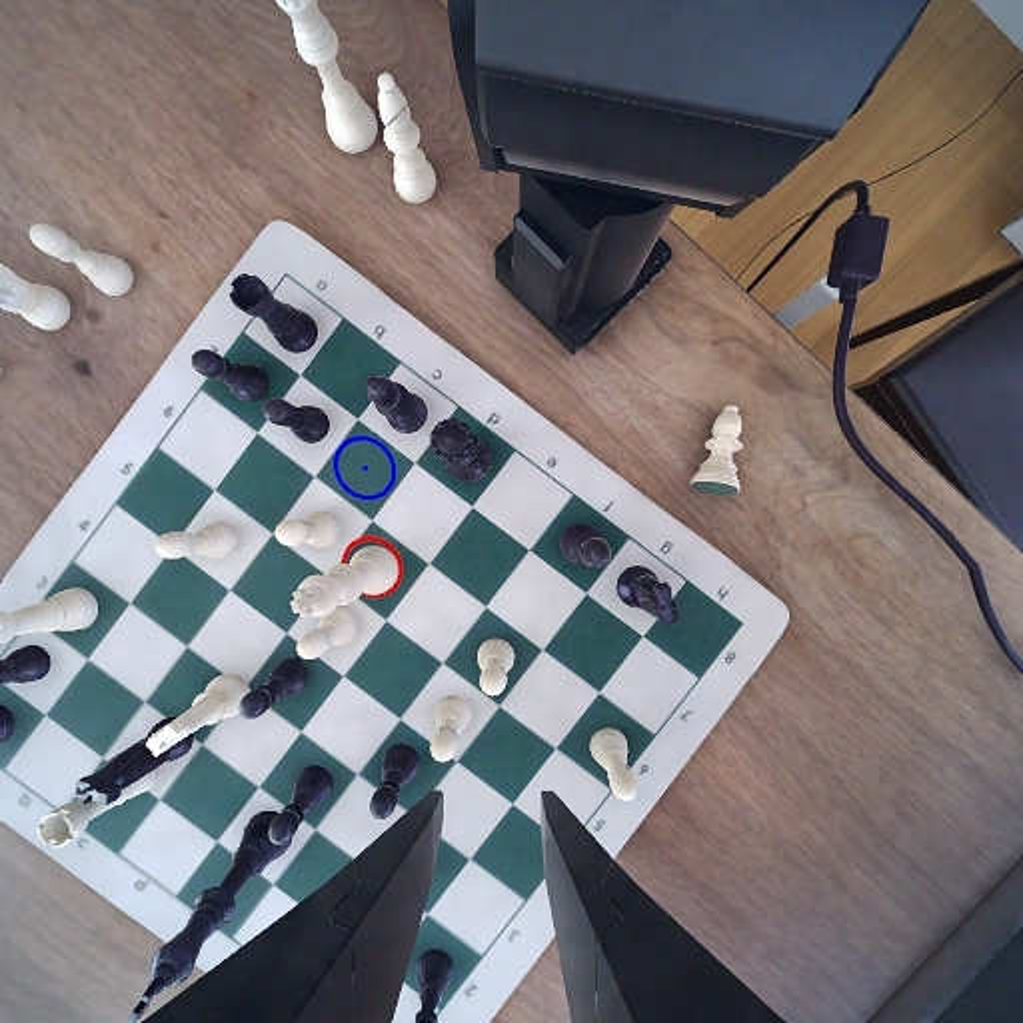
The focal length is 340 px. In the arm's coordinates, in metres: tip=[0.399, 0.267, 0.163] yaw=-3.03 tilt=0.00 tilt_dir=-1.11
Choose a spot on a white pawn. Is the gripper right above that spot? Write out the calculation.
White pawn: at (446, 736)
Spot straight below the gripper: (500, 675)
Gap right in the image ≈ -0.024 m
Gap up in the image ≈ -0.014 m
Image right, in the arm's axes = (cos(yaw), sin(yaw)) = (cos(-3.03), sin(-3.03)) = (-0.994, -0.111)
Image up, in the arm's axes = (-sin(yaw), cos(yaw)) = (0.111, -0.994)
Move = gap right · image right + gap up · image up = -0.024 · (-0.994, -0.111) + (-0.014) · (0.111, -0.994) = (0.022, 0.017) m
New position = tip + move = (0.399, 0.267) + (0.022, 0.017) = (0.421, 0.284) m
Distance to move = √(0.022² + 0.017²) = 0.028 m
Lined up (within 0.02 m)? 0.028 ≥ 0.02, so no
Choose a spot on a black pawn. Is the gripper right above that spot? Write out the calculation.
Black pawn: at (296, 674)
Spot straight below the gripper: (500, 675)
Gap right in the image ≈ -0.107 m
Gap up in the image ≈ 0.004 m
Image right, in the arm's axes = (cos(yaw), sin(yaw)) = (cos(-3.03), sin(-3.03)) = (-0.994, -0.111)
Image up, in the arm's axes = (-sin(yaw), cos(yaw)) = (0.111, -0.994)
Move = gap right · image right + gap up · image up = -0.107 · (-0.994, -0.111) + 0.004 · (0.111, -0.994) = (0.107, 0.008) m
New position = tip + move = (0.399, 0.267) + (0.107, 0.008) = (0.506, 0.275) m
Distance to move = √(0.107² + 0.008²) = 0.107 m
Lined up (within 0.02 m)? 0.107 ≥ 0.02, so no
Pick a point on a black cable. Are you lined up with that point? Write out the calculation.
Black cable: at (978, 590)
Spot straight below the gripper: (500, 675)
Gap right in the image ≈ 0.240 m
Gap up in the image ≈ 0.049 m
Image right, in the arm's axes = (cos(yaw), sin(yaw)) = (cos(-3.03), sin(-3.03)) = (-0.994, -0.111)
Image up, in the arm's axes = (-sin(yaw), cos(yaw)) = (0.111, -0.994)
Move = gap right · image right + gap up · image up = 0.240 · (-0.994, -0.111) + 0.049 · (0.111, -0.994) = (-0.233, -0.075) m
New position = tip + move = (0.399, 0.267) + (-0.233, -0.075) = (0.166, 0.192) m
Distance to move = √((-0.233)² + (-0.075)²) = 0.245 m
Lined up (within 0.02 m)? 0.245 ≥ 0.02, so no
